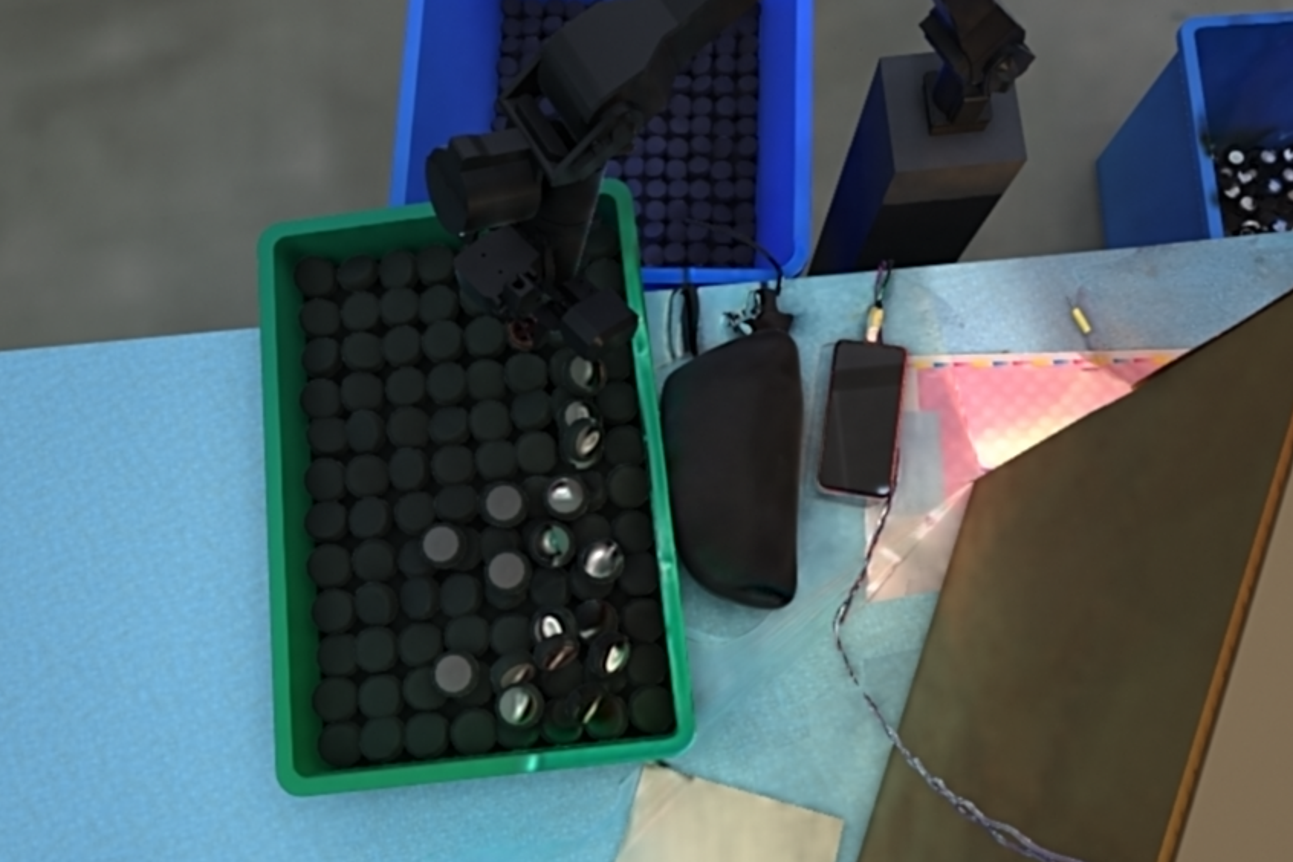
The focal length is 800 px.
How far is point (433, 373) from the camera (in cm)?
82.3
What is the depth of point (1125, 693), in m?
0.42
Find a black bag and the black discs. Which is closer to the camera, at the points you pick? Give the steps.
Black bag: at (714, 468), depth ≈ 74.0 cm
Black discs: at (352, 540), depth ≈ 81.8 cm
Depths: 74.0 < 81.8
Answer: black bag
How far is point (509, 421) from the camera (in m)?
0.81
